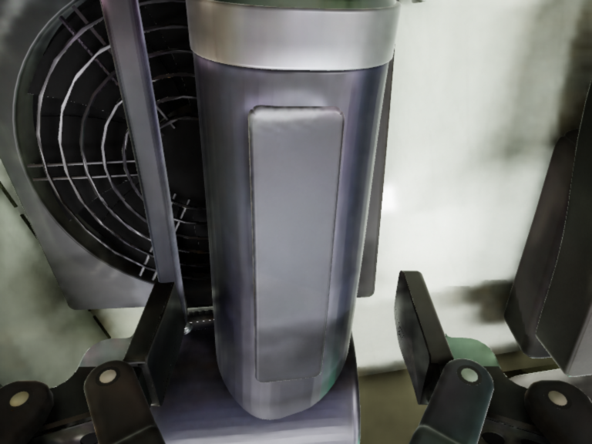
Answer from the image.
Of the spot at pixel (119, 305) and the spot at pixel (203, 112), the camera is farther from the spot at pixel (119, 305).
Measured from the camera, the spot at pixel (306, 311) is 12.0 centimetres away.
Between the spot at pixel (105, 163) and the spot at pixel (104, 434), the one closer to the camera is the spot at pixel (104, 434).
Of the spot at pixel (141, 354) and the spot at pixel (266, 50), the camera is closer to the spot at pixel (266, 50).
